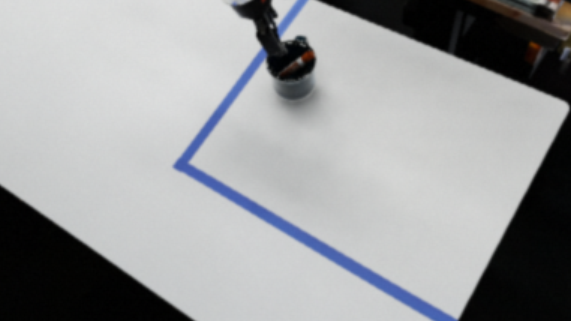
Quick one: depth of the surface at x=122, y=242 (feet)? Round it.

~4 ft.

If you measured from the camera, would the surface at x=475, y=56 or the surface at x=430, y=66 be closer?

The surface at x=430, y=66.

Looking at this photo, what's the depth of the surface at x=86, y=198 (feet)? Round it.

~4 ft.

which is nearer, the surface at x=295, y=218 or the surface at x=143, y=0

The surface at x=295, y=218.

